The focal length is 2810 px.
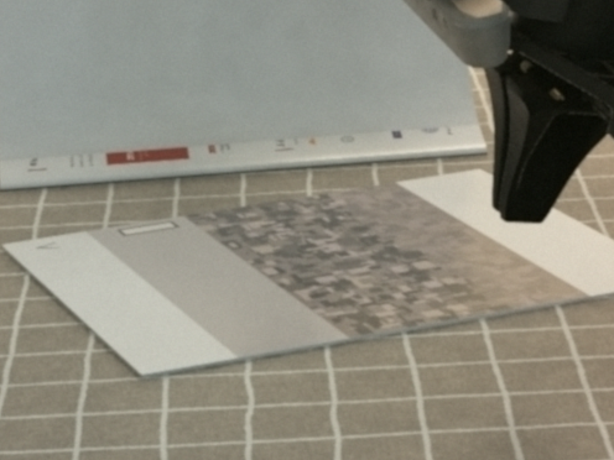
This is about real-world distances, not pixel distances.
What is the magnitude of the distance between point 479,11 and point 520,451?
0.192 meters

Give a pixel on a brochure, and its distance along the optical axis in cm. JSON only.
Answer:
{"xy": [426, 260], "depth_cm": 147.7}

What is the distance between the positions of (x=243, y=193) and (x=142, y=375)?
0.316 m

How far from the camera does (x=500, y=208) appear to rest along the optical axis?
1290 millimetres

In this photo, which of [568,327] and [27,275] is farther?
[27,275]

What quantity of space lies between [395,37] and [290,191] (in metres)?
0.158

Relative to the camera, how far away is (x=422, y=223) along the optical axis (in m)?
1.543

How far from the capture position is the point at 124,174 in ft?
5.453

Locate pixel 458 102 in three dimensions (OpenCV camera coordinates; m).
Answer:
(0.092, -0.078, 1.715)

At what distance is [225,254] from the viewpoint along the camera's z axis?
1505mm

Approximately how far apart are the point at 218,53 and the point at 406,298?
354mm

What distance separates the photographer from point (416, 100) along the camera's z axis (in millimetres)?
1714

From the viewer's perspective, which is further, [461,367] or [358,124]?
[358,124]

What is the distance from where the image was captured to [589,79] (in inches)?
47.92

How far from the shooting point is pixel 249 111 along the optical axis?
170.6 centimetres

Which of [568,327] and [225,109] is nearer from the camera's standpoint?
[568,327]

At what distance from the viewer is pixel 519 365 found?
132.2 cm

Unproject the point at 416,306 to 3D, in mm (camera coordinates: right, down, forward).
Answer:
(55, 38, 1405)
